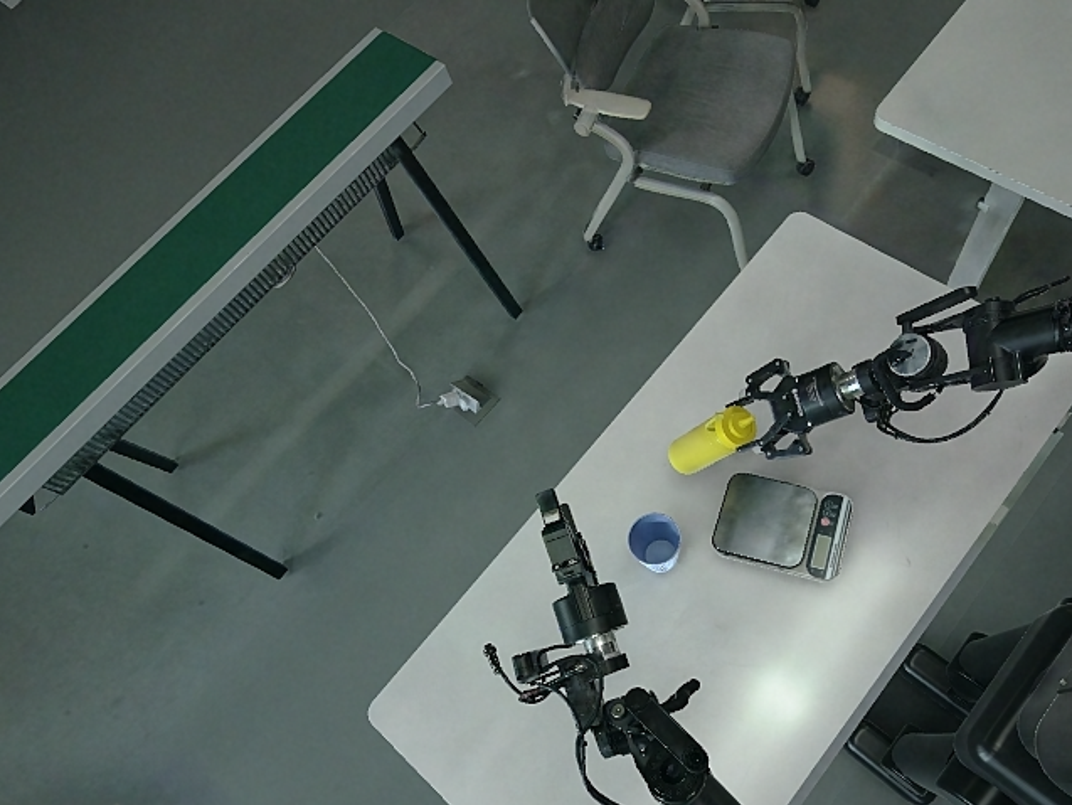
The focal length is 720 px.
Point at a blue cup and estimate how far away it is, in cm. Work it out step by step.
Location: (655, 551)
Endpoints: (631, 528), (679, 552)
Apparent size = sqrt((679 - 631)**2 + (552 - 528)**2) = 54 px
Real size ~ 8.7 cm
Depth = focal length * real size / apparent size = 720 * 8.7 / 54 = 116.0 cm
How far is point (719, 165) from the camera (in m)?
1.816
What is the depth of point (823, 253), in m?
1.347
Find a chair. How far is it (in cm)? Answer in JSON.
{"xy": [717, 125], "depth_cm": 185.9}
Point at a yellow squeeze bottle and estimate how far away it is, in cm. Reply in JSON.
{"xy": [690, 447], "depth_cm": 111.3}
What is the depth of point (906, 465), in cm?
118.6
